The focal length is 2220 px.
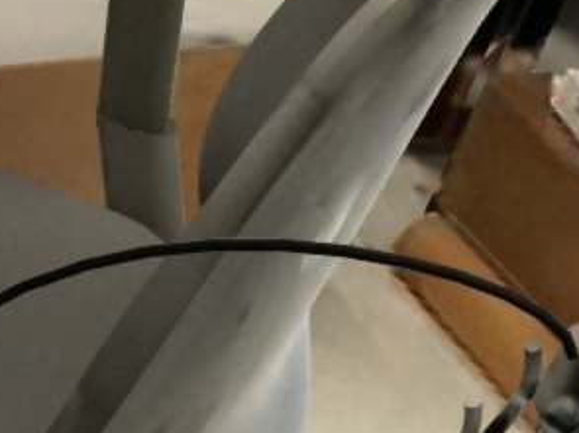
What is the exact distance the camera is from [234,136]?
4.701ft

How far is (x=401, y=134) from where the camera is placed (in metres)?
1.067

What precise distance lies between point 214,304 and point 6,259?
48.0 cm

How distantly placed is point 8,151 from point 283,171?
3.221ft

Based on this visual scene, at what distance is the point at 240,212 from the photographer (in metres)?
1.022

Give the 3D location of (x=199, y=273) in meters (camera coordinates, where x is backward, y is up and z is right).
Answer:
(-1.035, -0.026, -0.042)

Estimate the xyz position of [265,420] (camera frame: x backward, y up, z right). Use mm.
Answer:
(-1287, -117, -13)

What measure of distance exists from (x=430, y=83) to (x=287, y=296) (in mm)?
128

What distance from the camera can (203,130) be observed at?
6.850 ft

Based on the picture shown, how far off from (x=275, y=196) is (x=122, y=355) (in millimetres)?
112

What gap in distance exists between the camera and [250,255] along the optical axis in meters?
1.025

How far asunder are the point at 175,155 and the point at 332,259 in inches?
18.73

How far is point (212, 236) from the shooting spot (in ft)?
3.372

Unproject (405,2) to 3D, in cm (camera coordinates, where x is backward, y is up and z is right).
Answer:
(-97.5, 9.4, 5.1)

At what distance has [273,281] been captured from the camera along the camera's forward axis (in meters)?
1.054

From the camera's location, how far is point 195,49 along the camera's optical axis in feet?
6.630

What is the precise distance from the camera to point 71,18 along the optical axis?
2092mm
